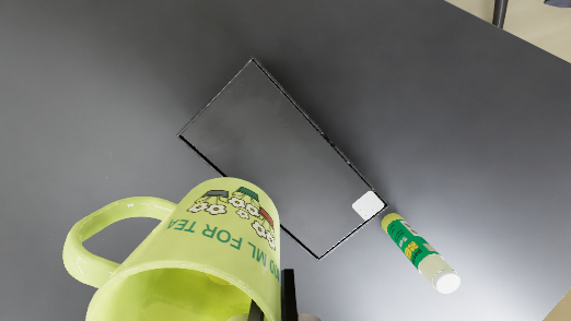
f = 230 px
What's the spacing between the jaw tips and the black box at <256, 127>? 12.8 cm
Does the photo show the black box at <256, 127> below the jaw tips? no
